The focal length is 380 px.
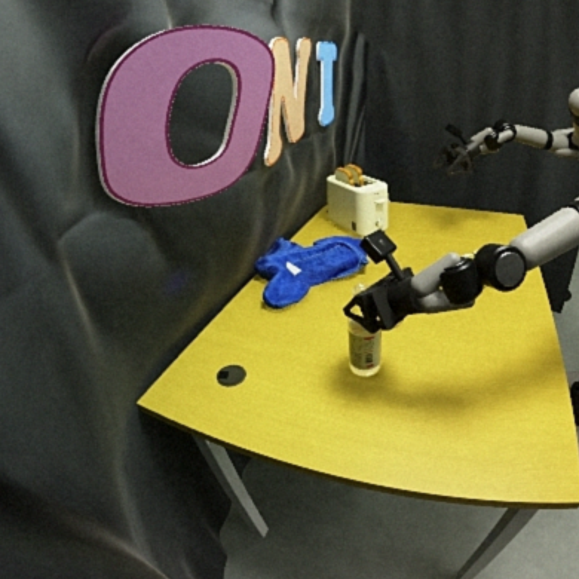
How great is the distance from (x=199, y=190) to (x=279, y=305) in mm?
362

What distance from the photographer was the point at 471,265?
1.531 ft

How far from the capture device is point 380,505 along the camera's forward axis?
1136mm

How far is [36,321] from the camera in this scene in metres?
0.38

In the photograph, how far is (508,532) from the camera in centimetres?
55.7

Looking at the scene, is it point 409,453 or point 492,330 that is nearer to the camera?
point 409,453

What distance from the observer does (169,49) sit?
435 mm

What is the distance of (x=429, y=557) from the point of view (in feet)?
3.07

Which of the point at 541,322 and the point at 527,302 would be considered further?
the point at 527,302

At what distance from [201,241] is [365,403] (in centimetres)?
45.4

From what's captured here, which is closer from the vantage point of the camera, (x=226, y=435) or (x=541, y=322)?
(x=226, y=435)

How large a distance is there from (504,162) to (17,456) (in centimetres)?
198.4

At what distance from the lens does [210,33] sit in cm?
44.5

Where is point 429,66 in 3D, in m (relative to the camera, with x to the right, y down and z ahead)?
(0.624, -1.031, 1.432)

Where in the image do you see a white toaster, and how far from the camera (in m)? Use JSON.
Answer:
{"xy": [351, 211], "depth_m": 1.185}

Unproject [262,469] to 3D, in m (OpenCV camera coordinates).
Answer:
(-0.125, 0.684, 1.328)

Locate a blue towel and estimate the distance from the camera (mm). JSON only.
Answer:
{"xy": [288, 263], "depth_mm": 1016}

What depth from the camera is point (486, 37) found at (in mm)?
1233

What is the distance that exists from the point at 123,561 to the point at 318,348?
22.67 inches
